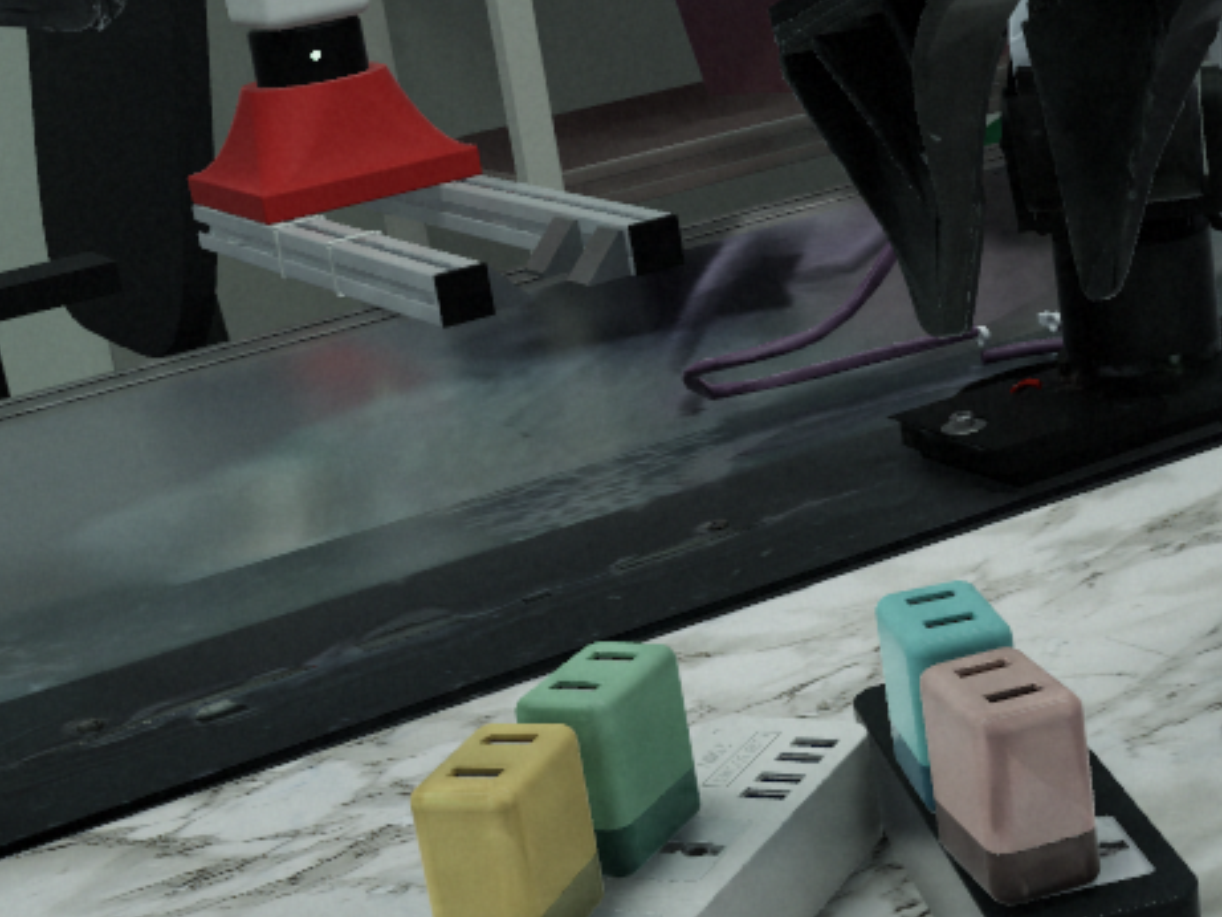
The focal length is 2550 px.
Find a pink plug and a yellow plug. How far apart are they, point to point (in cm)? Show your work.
Pink plug: pixel (976, 740), depth ≈ 55.9 cm
Yellow plug: pixel (486, 910), depth ≈ 56.5 cm
Difference across the image ≈ 11.5 cm
Depth difference = 56.5 - 55.9 = 0.6 cm
Total distance = √(difference across the image² + depth difference²) = √(11.5² + 0.6²) = 11.5 cm
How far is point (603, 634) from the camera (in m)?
0.864
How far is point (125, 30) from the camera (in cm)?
220.3
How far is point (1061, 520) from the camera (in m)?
0.917
